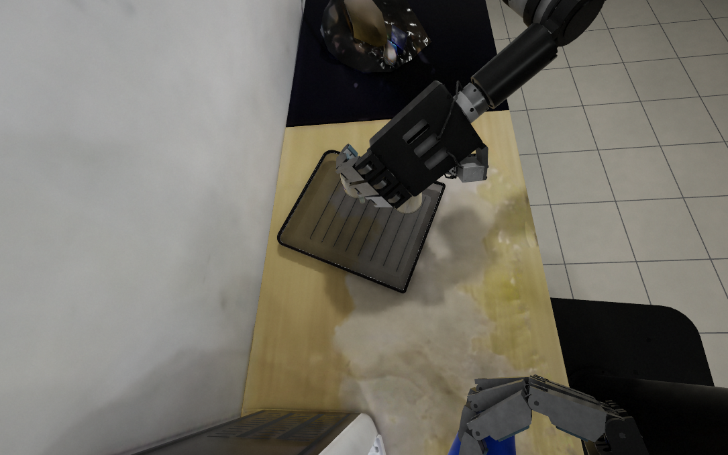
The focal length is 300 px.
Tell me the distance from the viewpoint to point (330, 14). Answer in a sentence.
The depth is 90.2 centimeters.

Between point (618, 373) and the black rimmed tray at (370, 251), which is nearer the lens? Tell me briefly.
The black rimmed tray at (370, 251), it seems.

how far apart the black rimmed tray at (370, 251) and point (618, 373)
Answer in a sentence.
The distance is about 77.5 centimeters.

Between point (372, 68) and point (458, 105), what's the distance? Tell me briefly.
Just about 60.7 centimeters.

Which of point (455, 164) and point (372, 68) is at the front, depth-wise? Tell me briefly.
Point (455, 164), it seems.

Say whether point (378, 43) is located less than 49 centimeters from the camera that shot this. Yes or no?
no

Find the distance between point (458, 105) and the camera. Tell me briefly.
About 37.4 centimeters from the camera.

